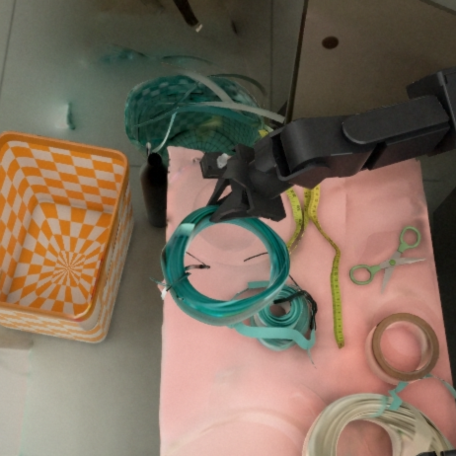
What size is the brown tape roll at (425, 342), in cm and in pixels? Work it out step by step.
Real size ≈ 11.0 cm
Opposite edges: (369, 365), (435, 332)
Size in the image = √((435 − 369)² + (365 − 332)²) = 74 px
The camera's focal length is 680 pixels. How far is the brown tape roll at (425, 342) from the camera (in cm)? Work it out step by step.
Distance = focal length × real size ÷ size in the image = 680 × 11.0 ÷ 74 = 101.1 cm
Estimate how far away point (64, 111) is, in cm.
150.1
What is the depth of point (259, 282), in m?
1.076
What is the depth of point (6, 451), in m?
1.251
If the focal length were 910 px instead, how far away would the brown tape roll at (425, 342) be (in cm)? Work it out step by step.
Distance = focal length × real size ÷ size in the image = 910 × 11.0 ÷ 74 = 135.3 cm
